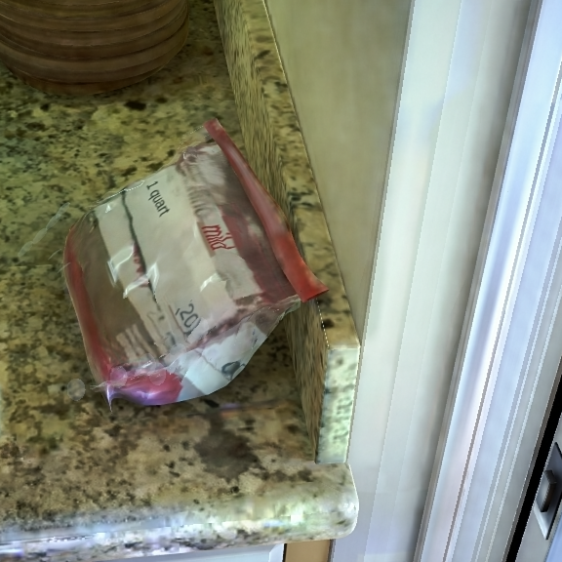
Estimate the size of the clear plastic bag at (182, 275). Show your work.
Physical size ≈ 15.4 cm
Endpoints: (81, 348), (279, 206)
Size in the image = √((279 - 81)² + (348 - 206)²) = 244 px
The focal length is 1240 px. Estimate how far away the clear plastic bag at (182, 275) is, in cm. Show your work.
Distance from the camera = focal length · physical size / size in the image = 1240 · 15.4 / 244 = 78.3 cm
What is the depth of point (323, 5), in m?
0.753
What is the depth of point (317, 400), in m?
0.732
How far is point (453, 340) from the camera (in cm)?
69.9
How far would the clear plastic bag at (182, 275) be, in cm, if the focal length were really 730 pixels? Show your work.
Distance from the camera = focal length · physical size / size in the image = 730 · 15.4 / 244 = 46.1 cm
